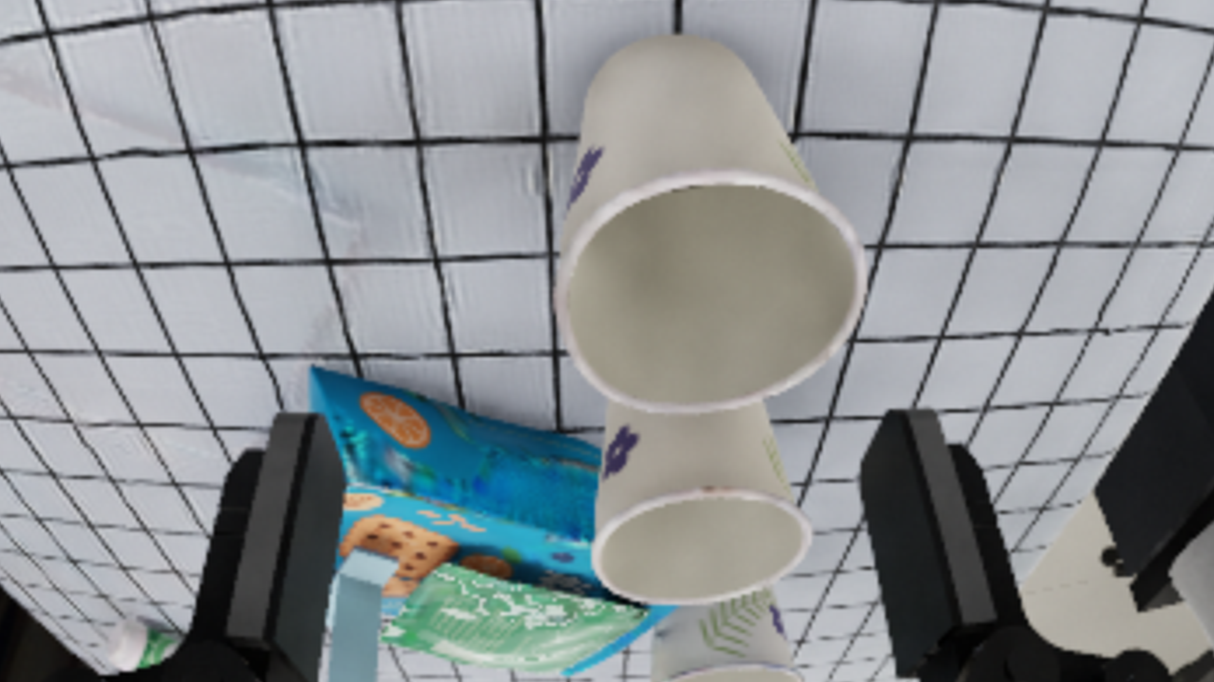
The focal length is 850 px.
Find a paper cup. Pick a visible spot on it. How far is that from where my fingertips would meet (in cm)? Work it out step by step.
Where the fingertips would meet: pixel (607, 415), depth ≈ 13.2 cm
Paper cup: pixel (652, 306), depth ≈ 22.8 cm
Ahead = object depth - fingertip depth = 22.8 - 13.2 = 9.6 cm
Right of the fingertips ≈ 1.7 cm
Down from the fingertips ≈ -1.3 cm
Straight-line distance = sqrt(ahead^2 + right^2 + down^2) = sqrt(9.6^2 + 1.7^2 + (-1.3)^2) = 9.8 cm
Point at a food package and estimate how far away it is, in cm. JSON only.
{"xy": [544, 634], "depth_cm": 34.8}
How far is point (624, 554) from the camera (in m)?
0.283
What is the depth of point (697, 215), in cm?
25.1
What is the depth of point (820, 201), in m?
0.165
